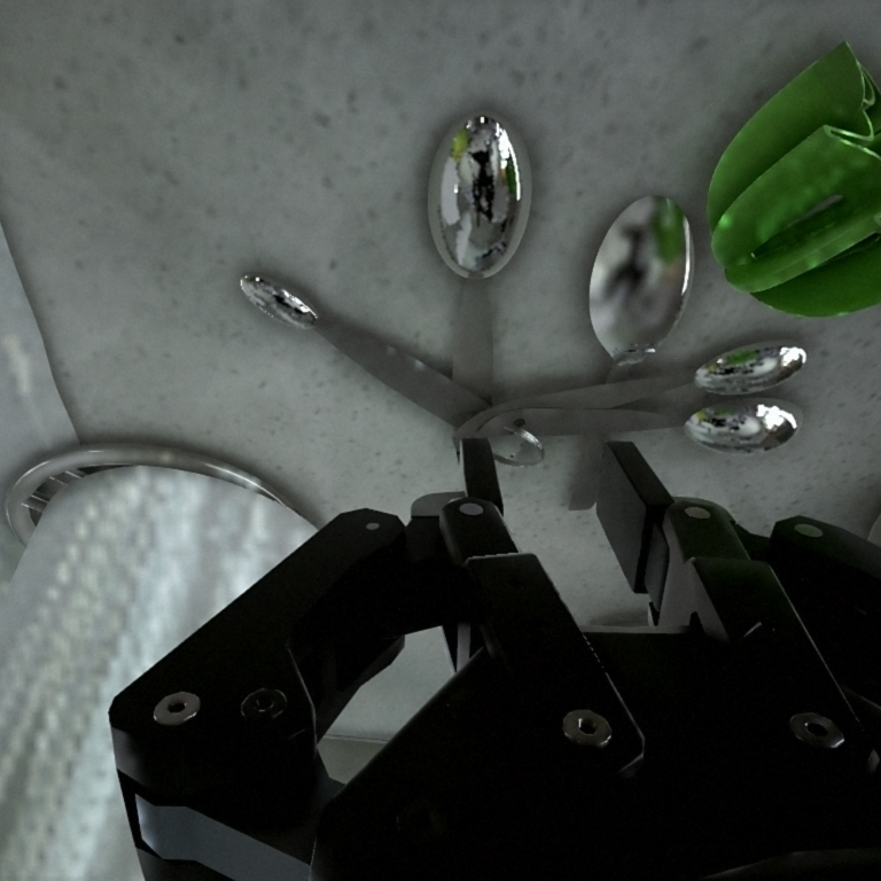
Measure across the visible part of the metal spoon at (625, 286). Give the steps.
Real size ≈ 3.3 cm
Endpoints: (590, 278), (686, 302)
Size in the image = √((686 - 590)² + (302 - 278)²) = 99 px
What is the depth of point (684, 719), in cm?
8.1
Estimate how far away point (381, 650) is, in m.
0.120
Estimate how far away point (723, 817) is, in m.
0.069
